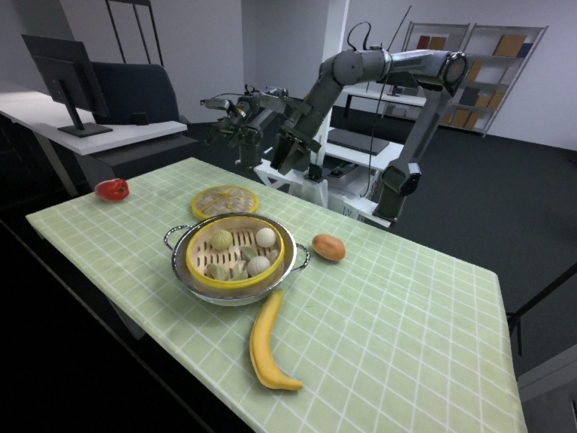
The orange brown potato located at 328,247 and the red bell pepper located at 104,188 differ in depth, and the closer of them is the orange brown potato.
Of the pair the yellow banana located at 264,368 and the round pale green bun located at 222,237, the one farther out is the round pale green bun.
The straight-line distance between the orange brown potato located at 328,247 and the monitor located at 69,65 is 139.3 cm.
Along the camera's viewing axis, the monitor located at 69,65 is 101.6 cm out.
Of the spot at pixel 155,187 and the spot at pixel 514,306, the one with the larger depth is the spot at pixel 514,306.
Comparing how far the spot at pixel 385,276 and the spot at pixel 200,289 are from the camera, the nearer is the spot at pixel 200,289.
